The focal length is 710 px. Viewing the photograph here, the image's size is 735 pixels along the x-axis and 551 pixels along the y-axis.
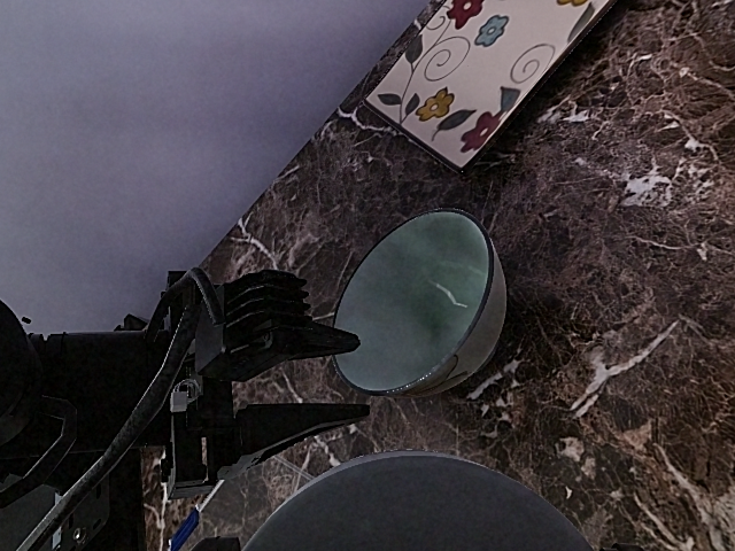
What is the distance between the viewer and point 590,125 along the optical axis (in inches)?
18.48

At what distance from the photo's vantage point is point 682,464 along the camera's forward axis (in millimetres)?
318

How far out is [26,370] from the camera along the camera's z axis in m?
0.249

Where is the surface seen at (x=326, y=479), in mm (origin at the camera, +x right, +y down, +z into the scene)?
(-5, 24, 85)

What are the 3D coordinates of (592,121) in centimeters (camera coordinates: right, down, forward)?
(15.0, -10.3, 47.1)

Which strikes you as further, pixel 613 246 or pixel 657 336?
pixel 613 246

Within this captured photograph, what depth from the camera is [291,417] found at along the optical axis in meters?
0.342

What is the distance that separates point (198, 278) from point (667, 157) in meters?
0.284

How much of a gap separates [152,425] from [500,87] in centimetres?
36.7

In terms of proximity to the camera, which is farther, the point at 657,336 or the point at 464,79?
the point at 464,79

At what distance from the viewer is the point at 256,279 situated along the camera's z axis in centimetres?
28.6

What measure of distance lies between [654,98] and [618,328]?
0.161 meters

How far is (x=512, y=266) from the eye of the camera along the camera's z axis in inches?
17.91

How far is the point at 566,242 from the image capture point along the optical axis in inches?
17.04

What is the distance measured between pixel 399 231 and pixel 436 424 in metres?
0.123

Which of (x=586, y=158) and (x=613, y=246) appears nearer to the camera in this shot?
(x=613, y=246)

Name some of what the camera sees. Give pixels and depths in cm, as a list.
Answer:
- bowl (431, 334): 45.7 cm
- beige floral slab (511, 45): 56.7 cm

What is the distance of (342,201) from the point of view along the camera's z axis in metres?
0.647
